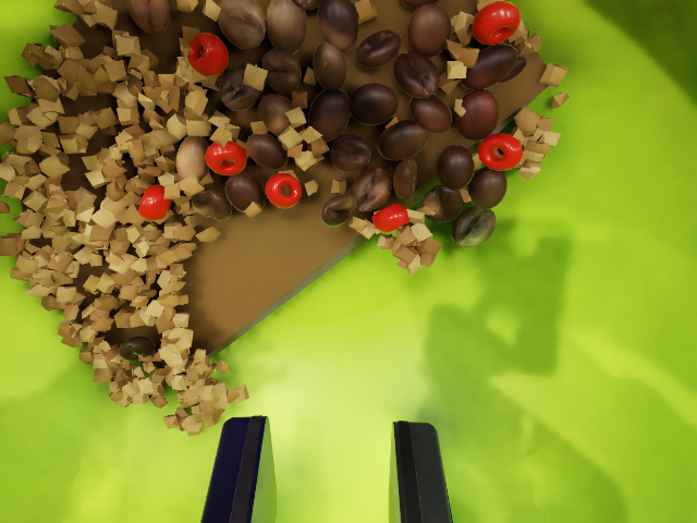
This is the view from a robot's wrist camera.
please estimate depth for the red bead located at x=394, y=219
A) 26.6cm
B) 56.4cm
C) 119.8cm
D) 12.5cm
D)
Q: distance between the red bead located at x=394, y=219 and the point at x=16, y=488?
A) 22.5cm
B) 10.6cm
B)
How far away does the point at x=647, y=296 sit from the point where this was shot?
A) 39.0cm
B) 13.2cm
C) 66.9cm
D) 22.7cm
B)
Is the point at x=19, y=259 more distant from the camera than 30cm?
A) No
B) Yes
A)
